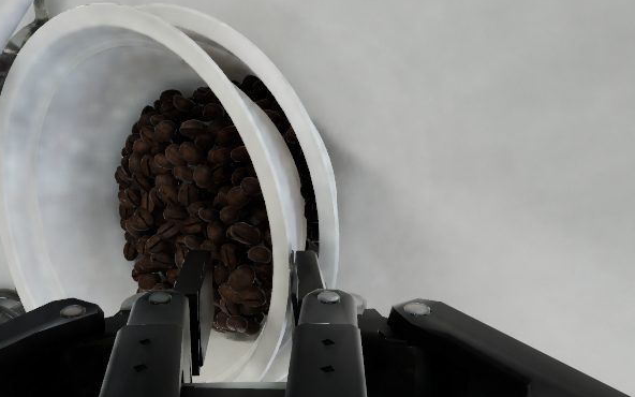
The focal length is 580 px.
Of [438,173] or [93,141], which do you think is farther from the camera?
[93,141]

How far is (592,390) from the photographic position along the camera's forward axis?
9.7cm

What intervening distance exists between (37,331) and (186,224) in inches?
4.82

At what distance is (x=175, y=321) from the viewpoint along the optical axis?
11.4cm

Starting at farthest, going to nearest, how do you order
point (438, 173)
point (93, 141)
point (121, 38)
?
point (93, 141) > point (438, 173) > point (121, 38)

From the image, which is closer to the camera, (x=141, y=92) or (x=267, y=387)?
(x=267, y=387)

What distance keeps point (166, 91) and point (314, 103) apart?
61 mm

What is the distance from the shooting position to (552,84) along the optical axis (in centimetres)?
19.9

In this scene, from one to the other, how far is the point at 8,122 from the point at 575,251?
21.6cm

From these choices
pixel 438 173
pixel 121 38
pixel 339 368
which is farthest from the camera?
pixel 438 173

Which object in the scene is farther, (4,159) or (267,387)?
(4,159)

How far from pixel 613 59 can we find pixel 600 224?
52 mm

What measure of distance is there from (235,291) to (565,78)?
0.129m

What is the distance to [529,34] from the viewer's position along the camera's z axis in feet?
0.654

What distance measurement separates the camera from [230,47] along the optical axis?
19.1 cm

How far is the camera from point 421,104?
0.221m

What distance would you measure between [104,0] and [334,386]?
0.262m

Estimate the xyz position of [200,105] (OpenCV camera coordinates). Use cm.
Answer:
(-4.8, -3.7, 23.5)

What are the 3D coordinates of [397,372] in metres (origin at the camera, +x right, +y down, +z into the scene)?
(0.016, 0.037, 0.123)

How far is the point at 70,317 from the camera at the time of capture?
11.7 cm

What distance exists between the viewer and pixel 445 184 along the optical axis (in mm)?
222

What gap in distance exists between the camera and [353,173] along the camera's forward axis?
239mm

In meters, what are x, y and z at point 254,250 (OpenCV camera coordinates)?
(-0.022, 0.018, 0.200)
